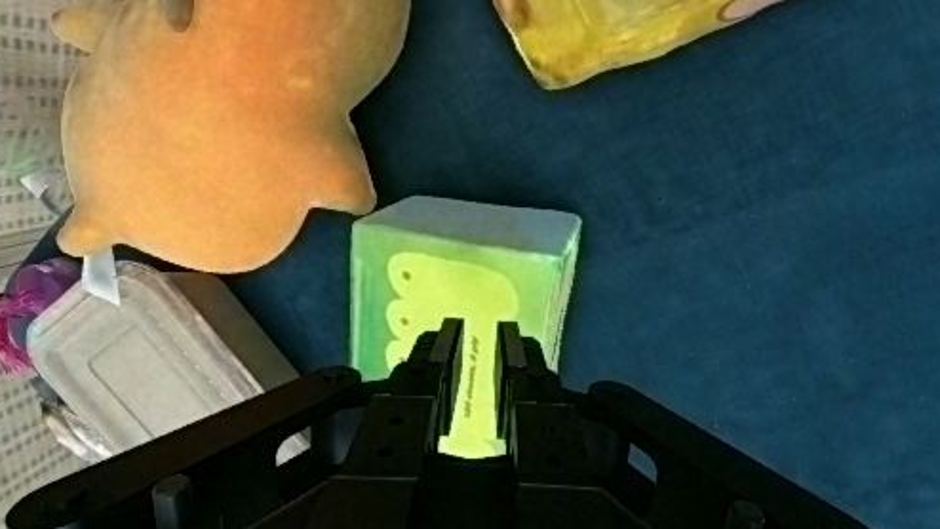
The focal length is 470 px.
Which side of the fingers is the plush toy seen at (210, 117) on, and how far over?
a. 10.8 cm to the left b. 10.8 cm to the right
a. 10.8 cm to the left
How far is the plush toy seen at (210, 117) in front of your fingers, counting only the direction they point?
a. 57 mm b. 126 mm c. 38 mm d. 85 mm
a. 57 mm
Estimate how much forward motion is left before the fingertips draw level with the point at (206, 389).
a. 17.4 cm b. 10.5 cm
b. 10.5 cm
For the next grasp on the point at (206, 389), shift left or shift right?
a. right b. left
b. left
